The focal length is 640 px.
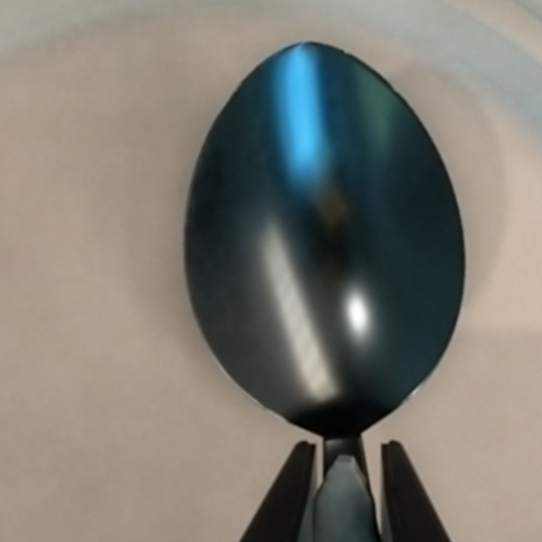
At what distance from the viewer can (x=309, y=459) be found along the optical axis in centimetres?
8.5

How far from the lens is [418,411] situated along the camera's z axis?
127 millimetres

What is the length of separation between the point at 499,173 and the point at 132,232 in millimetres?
70

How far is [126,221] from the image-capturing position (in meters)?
0.126

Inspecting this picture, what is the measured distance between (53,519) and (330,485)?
3.37 inches

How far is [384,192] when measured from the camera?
0.080 metres

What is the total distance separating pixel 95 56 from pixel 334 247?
63 millimetres

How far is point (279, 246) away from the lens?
85 millimetres

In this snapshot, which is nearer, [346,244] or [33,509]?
[346,244]

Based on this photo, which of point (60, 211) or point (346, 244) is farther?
point (60, 211)

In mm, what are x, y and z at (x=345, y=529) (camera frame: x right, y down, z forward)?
(10, 33, 81)

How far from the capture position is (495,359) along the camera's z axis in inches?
4.84

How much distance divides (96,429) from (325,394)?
0.067 m

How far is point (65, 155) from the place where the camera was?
125 mm

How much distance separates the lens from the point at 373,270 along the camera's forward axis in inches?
3.37

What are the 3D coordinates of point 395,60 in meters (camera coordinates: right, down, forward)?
(0.022, -0.038, 0.113)

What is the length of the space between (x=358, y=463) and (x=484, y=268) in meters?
0.054

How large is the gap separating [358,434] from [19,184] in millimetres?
82

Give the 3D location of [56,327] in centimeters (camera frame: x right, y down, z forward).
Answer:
(-4.1, 1.1, 13.3)

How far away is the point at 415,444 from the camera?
129 millimetres
